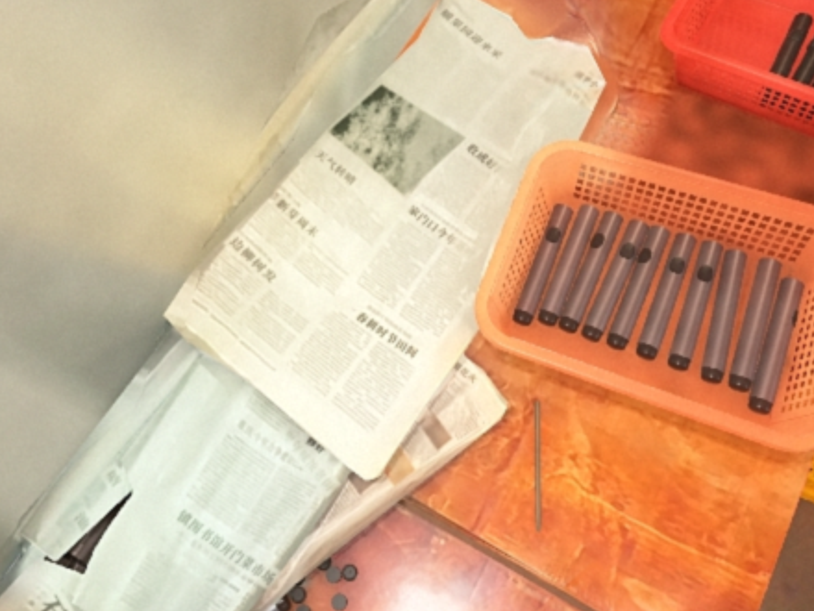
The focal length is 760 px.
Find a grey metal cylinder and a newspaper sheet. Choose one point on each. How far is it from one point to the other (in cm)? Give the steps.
Grey metal cylinder: pixel (783, 326), depth ~ 76.0 cm
Newspaper sheet: pixel (209, 476), depth ~ 72.2 cm
Offset across the image ~ 57.8 cm
Depth offset = 76.0 - 72.2 = 3.8 cm
Straight-line distance = sqrt(offset across the image**2 + depth offset**2) = sqrt(57.8**2 + 3.8**2) = 57.9 cm
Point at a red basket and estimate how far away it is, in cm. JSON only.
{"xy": [735, 45], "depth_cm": 96.9}
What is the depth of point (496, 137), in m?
0.864
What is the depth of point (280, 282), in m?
0.772
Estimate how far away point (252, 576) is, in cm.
68.7
